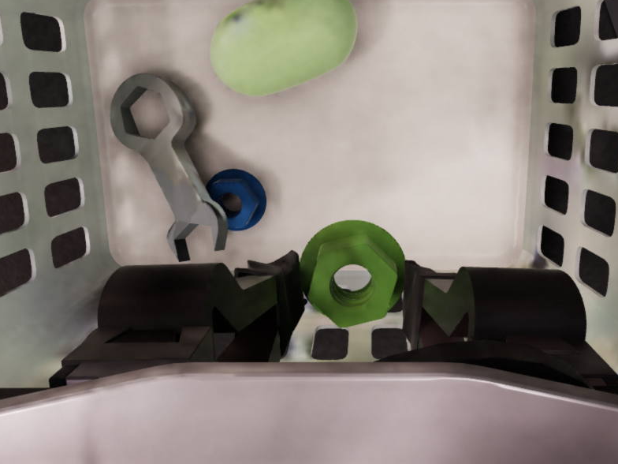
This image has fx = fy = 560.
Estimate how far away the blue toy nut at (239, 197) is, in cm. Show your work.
Real size ≈ 3.2 cm
Edge pixels: (224, 170), (254, 224)
Apparent size = sqrt((254 - 224)^2 + (224 - 170)^2) = 62 px
Depth = focal length * real size / apparent size = 560 * 3.2 / 62 = 28.9 cm
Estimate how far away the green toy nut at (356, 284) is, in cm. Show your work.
Real size ≈ 3.1 cm
Edge pixels: (341, 221), (365, 322)
Apparent size = sqrt((365 - 341)^2 + (322 - 221)^2) = 104 px
Depth = focal length * real size / apparent size = 560 * 3.1 / 104 = 16.7 cm
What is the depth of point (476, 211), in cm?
29.3
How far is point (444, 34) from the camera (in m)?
0.27
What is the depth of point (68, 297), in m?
0.26
